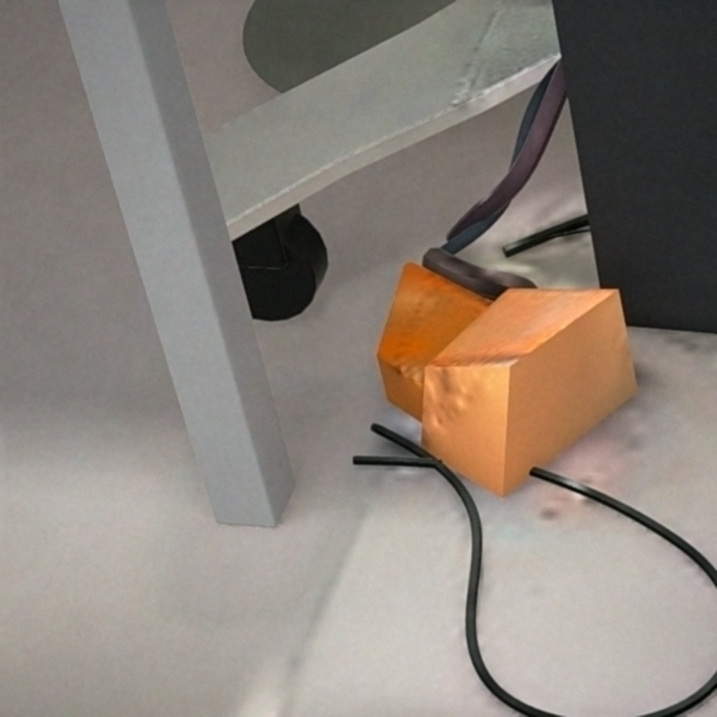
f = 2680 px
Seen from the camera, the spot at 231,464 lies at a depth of 156 centimetres.
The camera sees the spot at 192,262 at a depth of 146 centimetres.
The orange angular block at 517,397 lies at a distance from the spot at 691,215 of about 16 centimetres.
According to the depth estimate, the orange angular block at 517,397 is 153 centimetres from the camera.
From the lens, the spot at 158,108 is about 140 centimetres away.
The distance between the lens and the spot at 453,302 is 165 centimetres.
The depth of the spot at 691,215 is 159 centimetres.
